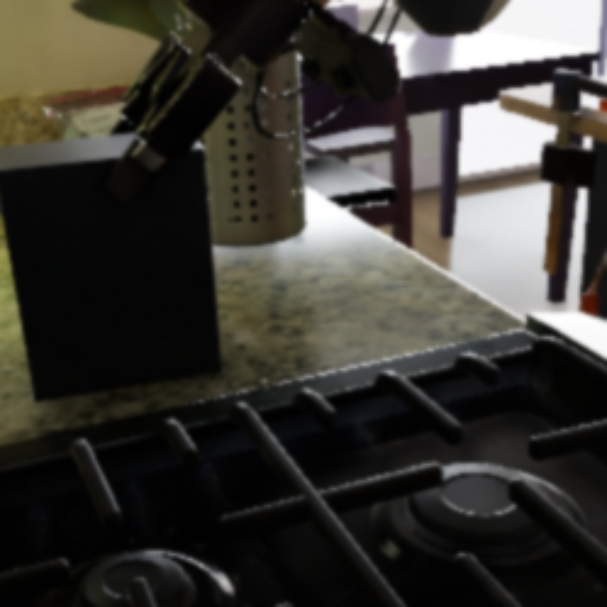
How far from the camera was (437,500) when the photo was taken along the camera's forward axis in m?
0.543

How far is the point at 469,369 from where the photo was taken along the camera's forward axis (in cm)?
64.9

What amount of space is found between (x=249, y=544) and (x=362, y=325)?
0.261 meters

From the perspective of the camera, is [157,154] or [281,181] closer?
[157,154]

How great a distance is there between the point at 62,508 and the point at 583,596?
0.982 feet

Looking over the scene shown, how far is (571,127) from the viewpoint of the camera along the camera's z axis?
1.181 metres

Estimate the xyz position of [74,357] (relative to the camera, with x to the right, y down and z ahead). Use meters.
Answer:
(-0.158, 0.037, 0.656)

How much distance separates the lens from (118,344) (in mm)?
662

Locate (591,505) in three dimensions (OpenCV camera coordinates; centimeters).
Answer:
(16.3, 11.6, 56.4)

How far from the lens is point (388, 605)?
0.421m

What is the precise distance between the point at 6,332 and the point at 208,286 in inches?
8.42

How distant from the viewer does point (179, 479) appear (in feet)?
1.971

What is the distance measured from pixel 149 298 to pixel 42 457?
134mm

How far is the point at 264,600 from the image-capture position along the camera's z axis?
49.5 cm

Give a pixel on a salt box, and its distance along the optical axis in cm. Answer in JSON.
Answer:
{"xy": [147, 262], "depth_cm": 64.6}

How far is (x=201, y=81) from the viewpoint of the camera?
58.0cm
